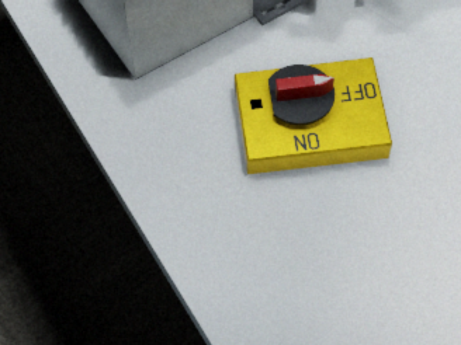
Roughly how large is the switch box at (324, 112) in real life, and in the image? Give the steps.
Actual size ~ 14.7 cm
Edges: (238, 123), (383, 106)
Size in pixels = sqrt((383 - 238)**2 + (123 - 106)**2) = 146 px
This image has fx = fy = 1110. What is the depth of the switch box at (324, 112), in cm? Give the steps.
Distance from the camera = focal length * actual size / size in pixels = 1110 * 14.7 / 146 = 111.8 cm
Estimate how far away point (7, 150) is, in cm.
206.7
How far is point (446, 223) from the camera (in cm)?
110.0
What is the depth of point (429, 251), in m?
1.09
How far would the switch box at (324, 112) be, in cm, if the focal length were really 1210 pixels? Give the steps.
Distance from the camera = focal length * actual size / size in pixels = 1210 * 14.7 / 146 = 121.8 cm
